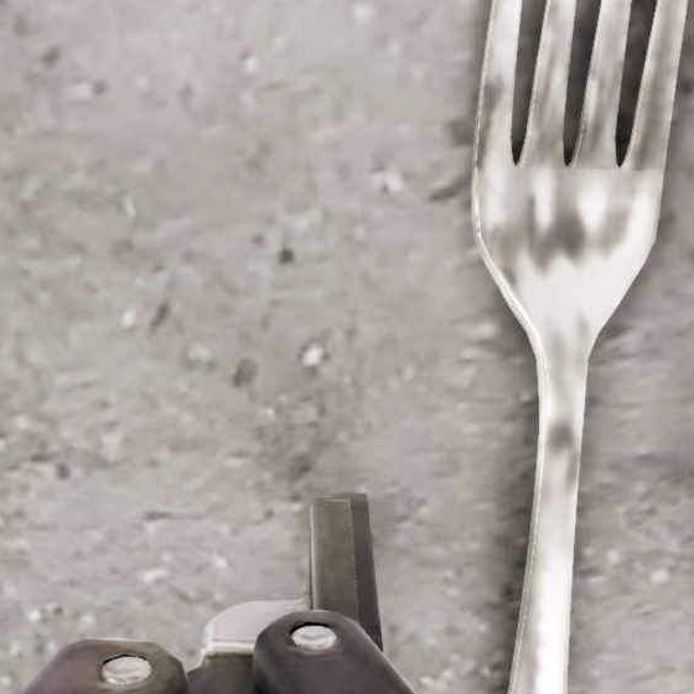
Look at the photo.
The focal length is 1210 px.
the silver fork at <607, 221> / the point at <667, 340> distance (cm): 2.1
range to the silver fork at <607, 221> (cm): 16.4
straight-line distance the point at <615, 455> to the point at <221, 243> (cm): 6.5
